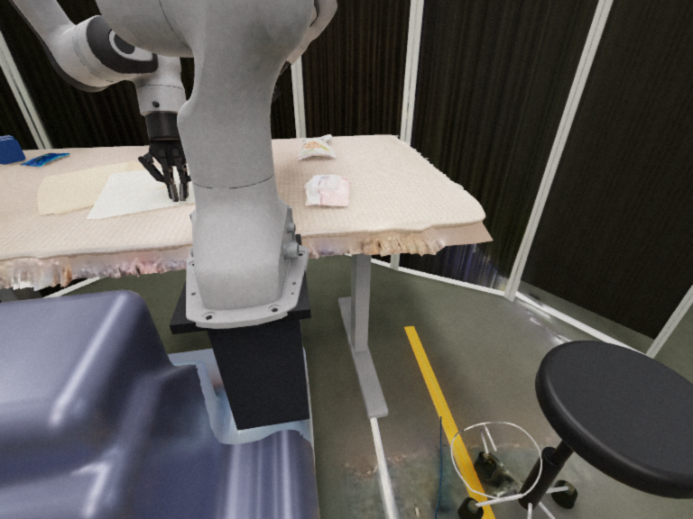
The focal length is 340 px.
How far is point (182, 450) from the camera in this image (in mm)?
485

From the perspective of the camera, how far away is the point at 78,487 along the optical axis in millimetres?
320

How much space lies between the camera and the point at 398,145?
1150mm

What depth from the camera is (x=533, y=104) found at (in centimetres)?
122.1

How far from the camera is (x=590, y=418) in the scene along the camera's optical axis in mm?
520

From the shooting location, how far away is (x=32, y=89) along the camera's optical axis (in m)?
1.33

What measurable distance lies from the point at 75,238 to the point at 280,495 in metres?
0.58

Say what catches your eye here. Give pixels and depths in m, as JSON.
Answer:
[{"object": "cream paper", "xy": [57, 191], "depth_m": 0.807}, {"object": "stool", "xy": [632, 395], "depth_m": 0.553}]

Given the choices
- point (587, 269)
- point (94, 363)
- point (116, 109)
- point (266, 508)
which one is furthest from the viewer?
point (116, 109)

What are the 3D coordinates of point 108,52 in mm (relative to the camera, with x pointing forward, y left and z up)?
(571, 394, 343)

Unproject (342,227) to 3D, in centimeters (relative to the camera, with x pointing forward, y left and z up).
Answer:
(65.7, 0.8, 6.1)

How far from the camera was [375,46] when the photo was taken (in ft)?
4.46

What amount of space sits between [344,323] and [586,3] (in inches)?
52.94

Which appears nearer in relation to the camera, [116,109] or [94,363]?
[94,363]

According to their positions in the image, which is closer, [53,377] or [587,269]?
[53,377]

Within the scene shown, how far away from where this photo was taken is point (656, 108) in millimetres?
1017

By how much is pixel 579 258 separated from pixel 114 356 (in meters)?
1.50

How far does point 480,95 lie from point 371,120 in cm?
45.3
